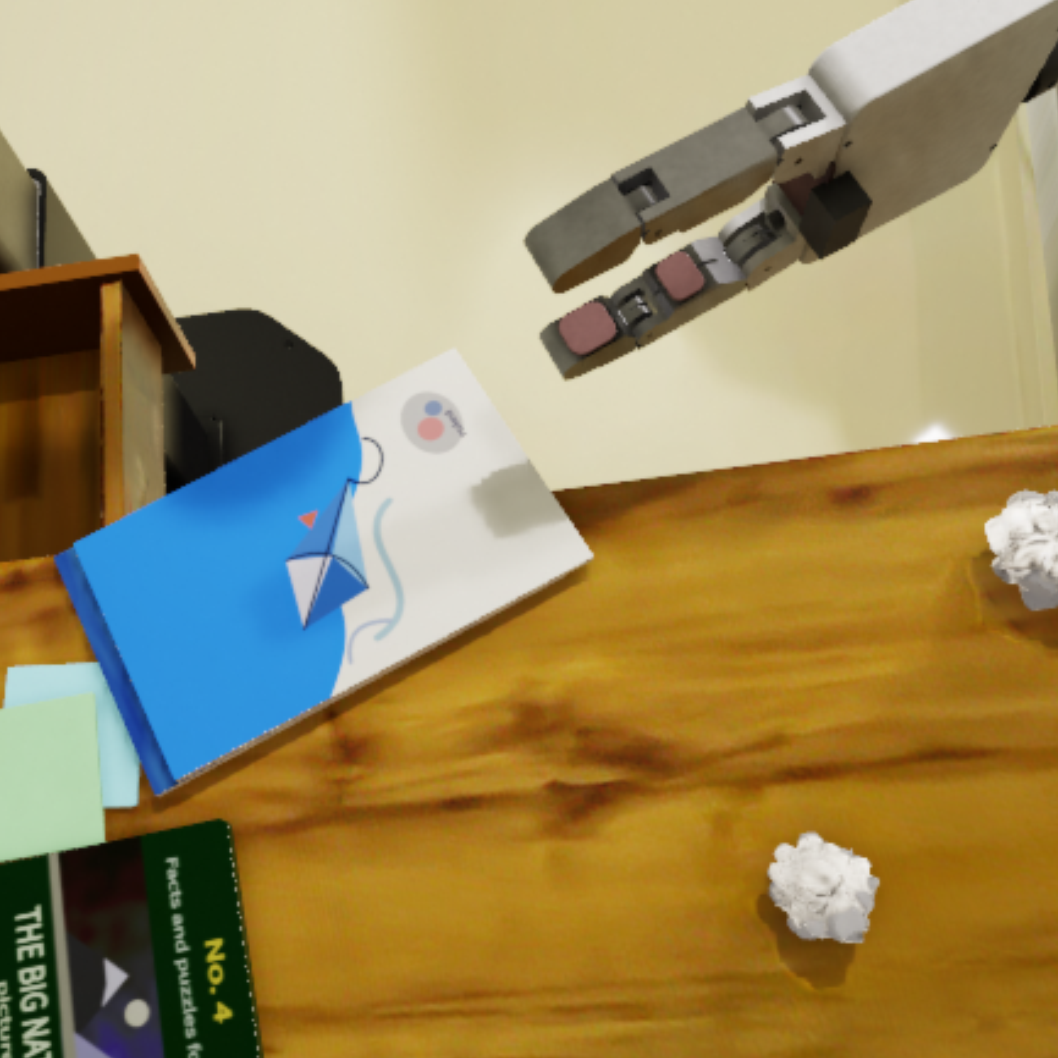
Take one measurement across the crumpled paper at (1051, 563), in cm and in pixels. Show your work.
Actual size ≈ 6.8 cm
Edge pixels: (1051, 491), (1051, 607)
Apparent size = 607 - 491 = 116 px
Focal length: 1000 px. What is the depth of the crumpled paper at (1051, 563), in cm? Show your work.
Distance = focal length · actual size / apparent size = 1000 · 6.8 / 116 = 58.6 cm
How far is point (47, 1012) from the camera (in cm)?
57.8
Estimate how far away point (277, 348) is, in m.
1.408
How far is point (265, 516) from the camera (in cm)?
66.1
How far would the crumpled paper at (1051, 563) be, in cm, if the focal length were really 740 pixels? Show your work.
Distance = focal length · actual size / apparent size = 740 · 6.8 / 116 = 43.4 cm
